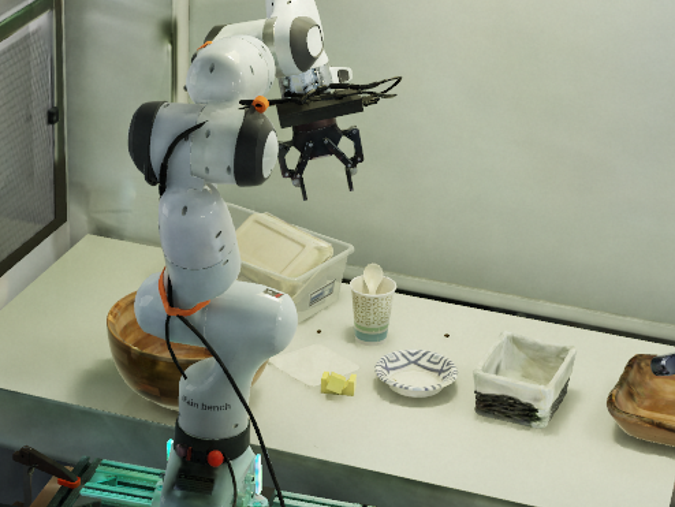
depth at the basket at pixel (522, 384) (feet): 12.2
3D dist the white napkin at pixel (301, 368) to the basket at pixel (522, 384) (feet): 1.4
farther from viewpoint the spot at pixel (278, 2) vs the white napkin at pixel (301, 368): white napkin at pixel (301, 368)
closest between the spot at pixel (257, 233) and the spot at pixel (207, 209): spot at pixel (207, 209)
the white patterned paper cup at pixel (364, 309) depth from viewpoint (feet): 13.0
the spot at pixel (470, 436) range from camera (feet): 12.2
